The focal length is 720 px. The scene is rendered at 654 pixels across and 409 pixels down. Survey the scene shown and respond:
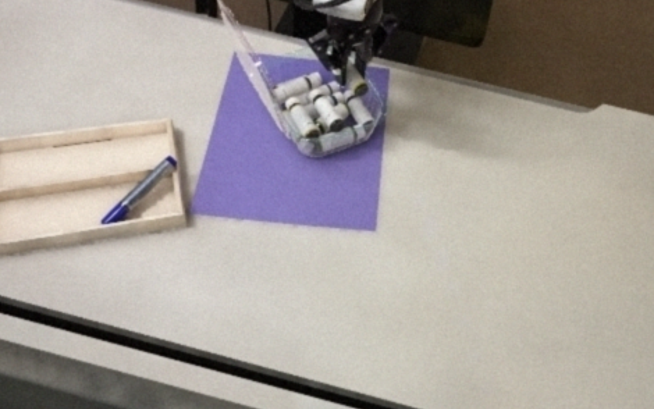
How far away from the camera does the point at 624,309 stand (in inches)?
37.44

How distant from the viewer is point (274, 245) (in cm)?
100.2

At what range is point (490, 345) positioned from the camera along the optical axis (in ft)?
3.013

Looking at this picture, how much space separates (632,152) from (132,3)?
2.869 feet

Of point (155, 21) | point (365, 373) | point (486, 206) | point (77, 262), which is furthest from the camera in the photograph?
point (155, 21)

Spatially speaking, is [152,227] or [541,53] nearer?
[152,227]

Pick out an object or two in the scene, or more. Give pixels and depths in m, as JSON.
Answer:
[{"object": "clear plastic box", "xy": [379, 105], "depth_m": 1.087}, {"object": "marker", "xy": [139, 194], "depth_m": 1.010}]

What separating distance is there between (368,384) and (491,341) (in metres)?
0.173

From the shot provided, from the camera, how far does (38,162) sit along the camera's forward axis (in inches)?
42.32

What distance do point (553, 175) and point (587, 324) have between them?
0.252 meters

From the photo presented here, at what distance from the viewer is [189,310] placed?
943 millimetres

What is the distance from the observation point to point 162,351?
39.97 inches

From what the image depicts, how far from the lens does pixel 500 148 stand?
3.652 ft

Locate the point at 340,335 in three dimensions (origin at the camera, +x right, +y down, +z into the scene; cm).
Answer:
(1.7, 16.8, 92.5)

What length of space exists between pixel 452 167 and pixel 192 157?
0.388 m

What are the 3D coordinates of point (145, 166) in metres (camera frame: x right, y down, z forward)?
(-0.260, -0.055, 1.074)

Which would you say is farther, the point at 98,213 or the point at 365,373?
the point at 98,213

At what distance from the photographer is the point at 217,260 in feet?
3.237
